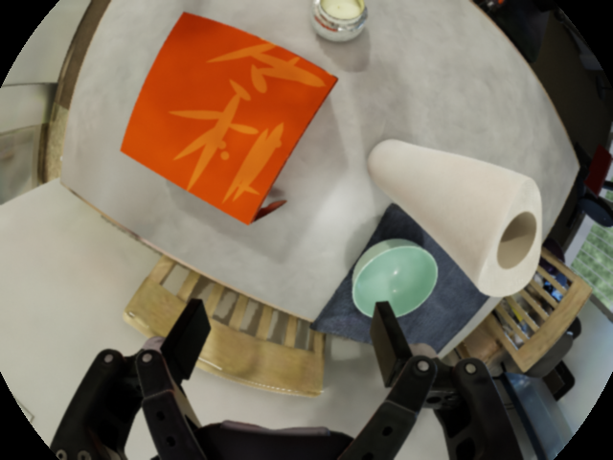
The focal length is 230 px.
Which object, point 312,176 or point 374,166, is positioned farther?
point 312,176

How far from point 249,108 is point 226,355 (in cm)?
41.6

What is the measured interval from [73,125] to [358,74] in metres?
0.587

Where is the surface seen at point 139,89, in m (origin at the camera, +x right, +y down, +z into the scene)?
(-0.291, -0.245, 0.278)

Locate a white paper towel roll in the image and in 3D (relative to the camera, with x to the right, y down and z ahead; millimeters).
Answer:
[488,213], at (92, -8, 93)

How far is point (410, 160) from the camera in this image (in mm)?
199

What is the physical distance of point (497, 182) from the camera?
0.308ft

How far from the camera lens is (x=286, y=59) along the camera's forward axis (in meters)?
0.198

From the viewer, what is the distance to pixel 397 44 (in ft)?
0.855

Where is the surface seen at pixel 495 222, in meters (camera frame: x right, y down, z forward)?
(0.091, -0.003, 0.086)

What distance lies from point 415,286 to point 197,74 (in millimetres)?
472

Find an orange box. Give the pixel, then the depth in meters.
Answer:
(225, 96), 0.212 meters

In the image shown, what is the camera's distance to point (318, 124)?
320mm

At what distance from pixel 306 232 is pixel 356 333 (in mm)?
288

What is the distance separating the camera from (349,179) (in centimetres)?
35.5

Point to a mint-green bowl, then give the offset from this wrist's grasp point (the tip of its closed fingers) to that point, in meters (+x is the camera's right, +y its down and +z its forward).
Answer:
(393, 262), offset (0.171, 0.021, 0.289)

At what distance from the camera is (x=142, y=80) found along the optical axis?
272 millimetres

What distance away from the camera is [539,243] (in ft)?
0.328

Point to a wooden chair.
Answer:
(526, 357)

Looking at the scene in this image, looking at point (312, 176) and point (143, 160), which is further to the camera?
point (312, 176)
